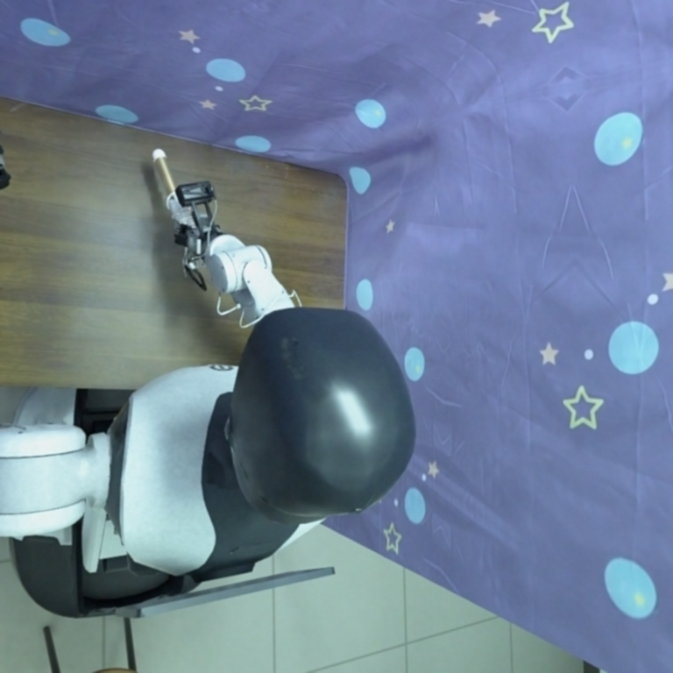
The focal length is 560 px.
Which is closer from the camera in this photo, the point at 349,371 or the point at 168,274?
the point at 349,371

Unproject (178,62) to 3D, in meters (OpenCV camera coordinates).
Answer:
(-0.291, -0.504, 1.036)

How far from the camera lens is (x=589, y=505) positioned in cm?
81.8

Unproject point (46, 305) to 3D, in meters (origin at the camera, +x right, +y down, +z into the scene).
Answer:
(-0.611, -0.065, 1.183)

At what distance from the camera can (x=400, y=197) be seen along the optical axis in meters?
1.270

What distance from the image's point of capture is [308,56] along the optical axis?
0.997m

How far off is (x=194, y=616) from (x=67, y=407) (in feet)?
3.151

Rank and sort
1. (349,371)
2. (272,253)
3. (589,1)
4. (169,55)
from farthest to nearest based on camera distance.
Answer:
(272,253) > (169,55) > (589,1) > (349,371)

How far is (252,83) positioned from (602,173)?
2.155 ft

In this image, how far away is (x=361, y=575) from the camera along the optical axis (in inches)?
91.48

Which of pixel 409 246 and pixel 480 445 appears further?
pixel 409 246

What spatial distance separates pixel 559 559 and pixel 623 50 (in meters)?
0.752

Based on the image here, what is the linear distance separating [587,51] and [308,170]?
2.586 ft

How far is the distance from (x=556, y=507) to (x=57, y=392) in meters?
1.290

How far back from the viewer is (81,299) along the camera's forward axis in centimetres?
121.5

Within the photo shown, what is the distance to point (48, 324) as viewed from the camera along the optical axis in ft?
3.880

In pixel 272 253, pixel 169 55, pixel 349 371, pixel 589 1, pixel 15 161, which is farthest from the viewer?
pixel 272 253

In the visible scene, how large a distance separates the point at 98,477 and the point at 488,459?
64.7 cm

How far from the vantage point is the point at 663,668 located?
709mm

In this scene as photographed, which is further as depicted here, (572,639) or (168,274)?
(168,274)

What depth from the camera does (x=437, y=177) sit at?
44.99 inches

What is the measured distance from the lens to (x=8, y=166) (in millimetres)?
1166

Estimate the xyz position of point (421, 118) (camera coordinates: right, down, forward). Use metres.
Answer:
(0.172, -0.439, 1.134)
